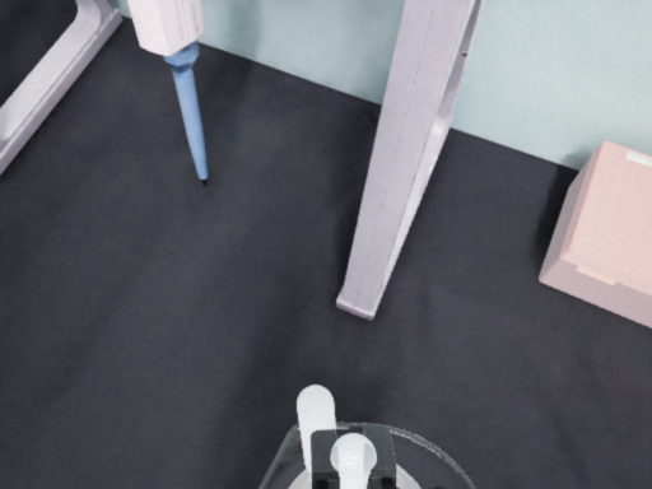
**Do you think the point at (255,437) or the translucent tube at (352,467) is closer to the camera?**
the translucent tube at (352,467)

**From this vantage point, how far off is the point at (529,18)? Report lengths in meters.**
The camera is 0.307 m from the point at (529,18).

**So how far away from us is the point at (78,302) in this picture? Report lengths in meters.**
The depth is 0.354 m.

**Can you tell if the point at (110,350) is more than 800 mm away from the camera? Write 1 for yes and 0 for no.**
0

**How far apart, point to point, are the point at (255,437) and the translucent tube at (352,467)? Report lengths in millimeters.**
It comes to 182 mm.

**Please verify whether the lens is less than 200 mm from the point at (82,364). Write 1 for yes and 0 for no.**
0

